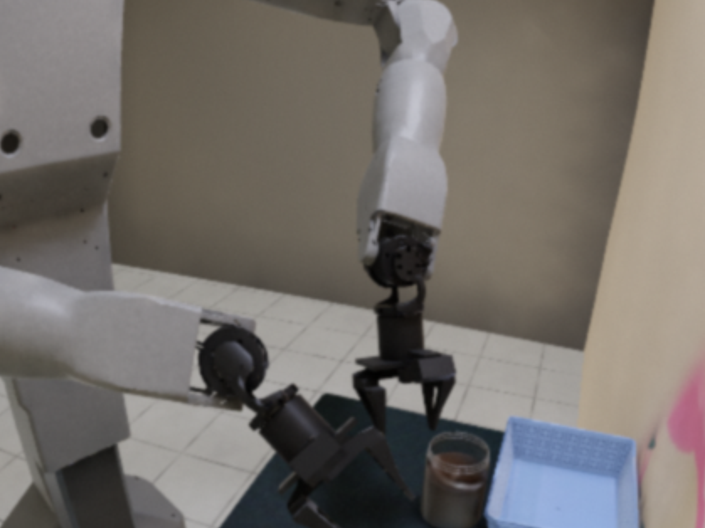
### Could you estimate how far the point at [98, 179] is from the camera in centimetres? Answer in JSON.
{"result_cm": 79.1}

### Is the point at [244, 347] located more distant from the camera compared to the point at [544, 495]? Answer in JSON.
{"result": false}

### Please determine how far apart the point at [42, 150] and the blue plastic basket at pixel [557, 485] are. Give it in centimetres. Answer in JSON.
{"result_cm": 89.3}

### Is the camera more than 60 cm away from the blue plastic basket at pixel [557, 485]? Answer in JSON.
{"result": true}

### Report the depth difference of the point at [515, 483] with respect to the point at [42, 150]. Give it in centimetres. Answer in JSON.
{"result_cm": 22.0}

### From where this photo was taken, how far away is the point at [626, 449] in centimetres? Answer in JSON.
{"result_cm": 91.0}

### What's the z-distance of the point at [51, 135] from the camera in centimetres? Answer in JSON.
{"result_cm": 70.1}

